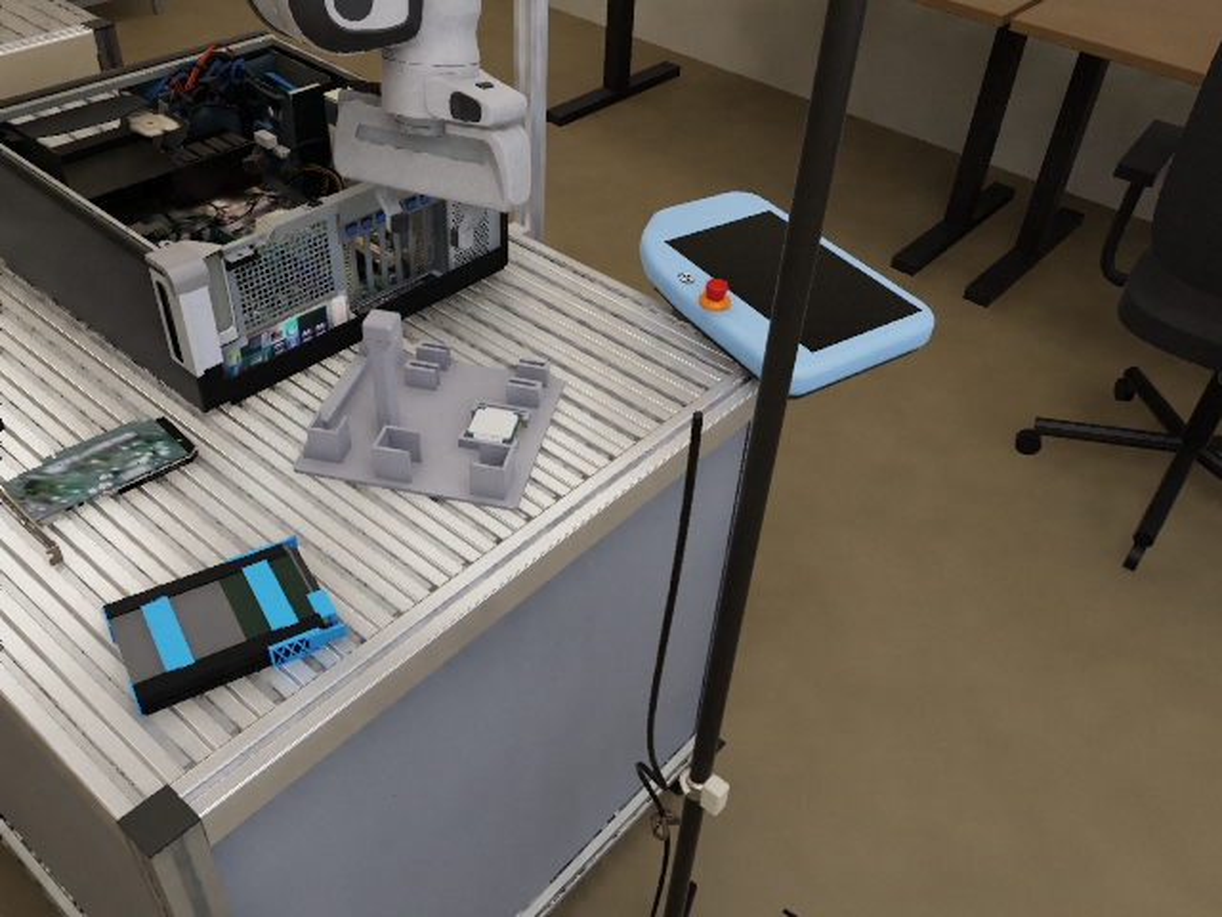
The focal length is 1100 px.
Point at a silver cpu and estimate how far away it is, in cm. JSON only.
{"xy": [508, 421], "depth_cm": 110.5}
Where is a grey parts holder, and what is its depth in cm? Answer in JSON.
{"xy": [409, 436], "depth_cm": 104.9}
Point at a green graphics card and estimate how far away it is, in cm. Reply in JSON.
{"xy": [149, 442], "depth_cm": 105.5}
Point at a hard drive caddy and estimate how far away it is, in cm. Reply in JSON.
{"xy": [275, 608], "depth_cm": 89.7}
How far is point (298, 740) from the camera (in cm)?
83.1
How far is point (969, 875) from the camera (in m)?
1.668
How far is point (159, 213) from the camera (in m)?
1.353
